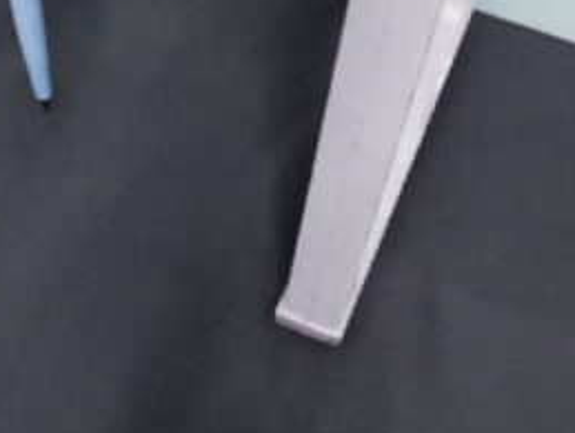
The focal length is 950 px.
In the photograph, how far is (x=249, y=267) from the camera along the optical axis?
1.187 feet

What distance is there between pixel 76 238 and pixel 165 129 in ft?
0.189

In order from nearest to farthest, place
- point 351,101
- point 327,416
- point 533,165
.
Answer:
point 351,101 → point 327,416 → point 533,165

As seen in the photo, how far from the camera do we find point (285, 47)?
402mm

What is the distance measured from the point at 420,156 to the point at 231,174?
76 mm

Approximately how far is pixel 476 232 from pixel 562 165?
0.047 meters

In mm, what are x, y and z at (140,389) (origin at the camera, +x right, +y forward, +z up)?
(-53, 341, -62)

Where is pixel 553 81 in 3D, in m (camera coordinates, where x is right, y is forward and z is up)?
(0.110, 0.400, 0.056)

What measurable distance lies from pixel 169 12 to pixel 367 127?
17.9 cm

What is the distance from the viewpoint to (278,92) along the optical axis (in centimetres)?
39.3

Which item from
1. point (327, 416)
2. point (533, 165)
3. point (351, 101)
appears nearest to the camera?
point (351, 101)

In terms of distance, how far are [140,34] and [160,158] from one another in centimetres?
6.0

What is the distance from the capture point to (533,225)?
373 mm

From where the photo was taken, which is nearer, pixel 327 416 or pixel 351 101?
pixel 351 101

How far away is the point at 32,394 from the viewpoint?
1.113ft

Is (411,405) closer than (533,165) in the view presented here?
Yes

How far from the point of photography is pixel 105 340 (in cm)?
34.8

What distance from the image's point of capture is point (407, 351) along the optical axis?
0.350m

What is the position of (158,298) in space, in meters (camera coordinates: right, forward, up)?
(-0.048, 0.355, -0.031)

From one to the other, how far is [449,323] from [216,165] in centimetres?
10.9

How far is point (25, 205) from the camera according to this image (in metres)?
0.369

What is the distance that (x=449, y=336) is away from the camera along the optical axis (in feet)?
1.159
